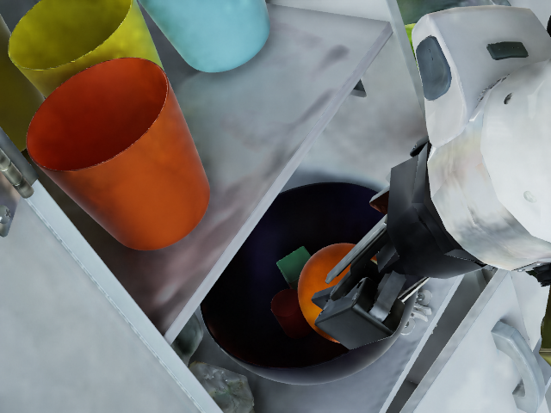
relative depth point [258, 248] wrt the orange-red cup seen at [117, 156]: 332 mm.
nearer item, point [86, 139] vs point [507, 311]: Point [86, 139].
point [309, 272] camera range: 688 mm.
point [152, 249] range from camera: 506 mm.
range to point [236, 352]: 711 mm.
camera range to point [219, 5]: 544 mm.
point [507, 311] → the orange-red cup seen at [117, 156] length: 412 mm.
